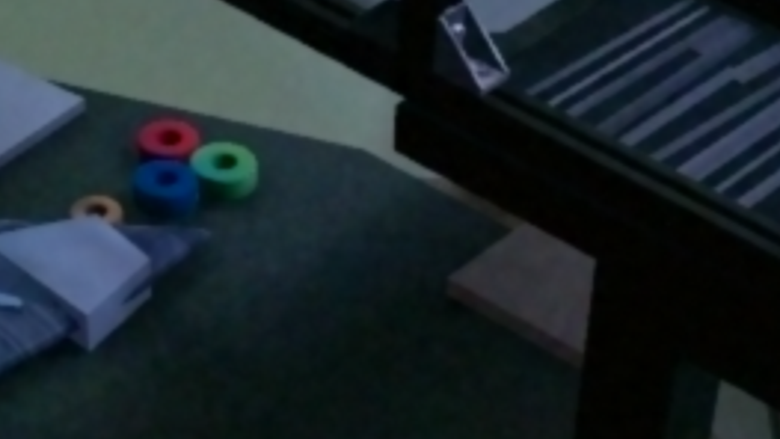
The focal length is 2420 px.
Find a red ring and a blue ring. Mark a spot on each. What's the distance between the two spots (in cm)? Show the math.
Red ring: at (173, 137), depth ~ 139.3 cm
Blue ring: at (161, 194), depth ~ 134.3 cm
Offset across the image ~ 4.0 cm
Depth offset = 139.3 - 134.3 = 5.0 cm
Straight-line distance = sqrt(offset across the image**2 + depth offset**2) = sqrt(4.0**2 + 5.0**2) = 6.4 cm
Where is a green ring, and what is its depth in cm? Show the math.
Location: (215, 170)
Edge pixels: (196, 172), (257, 172)
Span in the image = 257 - 196 = 61 px
Actual span ~ 3.4 cm
Distance from the camera = focal length * actual span / span in the image = 2420 * 3.4 / 61 = 134.9 cm
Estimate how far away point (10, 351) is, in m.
1.238
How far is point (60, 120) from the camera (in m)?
1.404
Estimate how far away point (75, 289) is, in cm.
126.5
